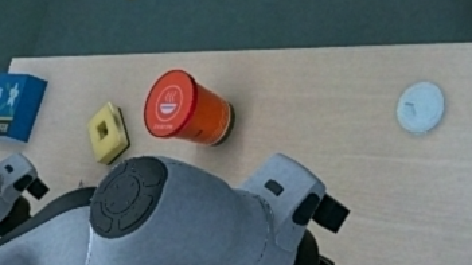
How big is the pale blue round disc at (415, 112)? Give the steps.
True size ≈ 7.3 cm
Opposite edges: (402, 126), (439, 88)
Size in the image = sqrt((439 - 402)^2 + (126 - 88)^2) = 53 px
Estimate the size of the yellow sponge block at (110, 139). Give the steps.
True size ≈ 10.4 cm
Opposite edges: (103, 107), (115, 159)
Size in the image = sqrt((115 - 103)^2 + (159 - 107)^2) = 53 px
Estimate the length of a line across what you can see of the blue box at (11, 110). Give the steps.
True size ≈ 14.6 cm
Opposite edges: (1, 140), (24, 73)
Size in the image = sqrt((24 - 1)^2 + (140 - 73)^2) = 71 px
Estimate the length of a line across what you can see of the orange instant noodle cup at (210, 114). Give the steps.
True size ≈ 8.3 cm
Opposite edges: (198, 143), (219, 95)
Size in the image = sqrt((219 - 198)^2 + (143 - 95)^2) = 52 px
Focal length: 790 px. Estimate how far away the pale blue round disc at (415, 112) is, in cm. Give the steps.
Depth = focal length * true size / size in the image = 790 * 7.3 / 53 = 108.8 cm
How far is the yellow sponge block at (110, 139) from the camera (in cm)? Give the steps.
Depth = focal length * true size / size in the image = 790 * 10.4 / 53 = 155.0 cm
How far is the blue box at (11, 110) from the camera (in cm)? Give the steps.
Depth = focal length * true size / size in the image = 790 * 14.6 / 71 = 162.5 cm
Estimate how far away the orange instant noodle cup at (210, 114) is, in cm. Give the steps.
Depth = focal length * true size / size in the image = 790 * 8.3 / 52 = 126.1 cm
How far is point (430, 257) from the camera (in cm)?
98.5
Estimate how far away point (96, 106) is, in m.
1.544
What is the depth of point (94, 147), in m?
1.452
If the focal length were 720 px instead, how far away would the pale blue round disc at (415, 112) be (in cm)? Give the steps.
Depth = focal length * true size / size in the image = 720 * 7.3 / 53 = 99.2 cm
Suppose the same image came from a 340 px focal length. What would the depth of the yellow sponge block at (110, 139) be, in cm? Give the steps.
Depth = focal length * true size / size in the image = 340 * 10.4 / 53 = 66.7 cm
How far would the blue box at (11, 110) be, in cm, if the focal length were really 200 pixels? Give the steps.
Depth = focal length * true size / size in the image = 200 * 14.6 / 71 = 41.1 cm
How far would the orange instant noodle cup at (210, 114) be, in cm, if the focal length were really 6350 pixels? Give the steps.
Depth = focal length * true size / size in the image = 6350 * 8.3 / 52 = 1013.6 cm
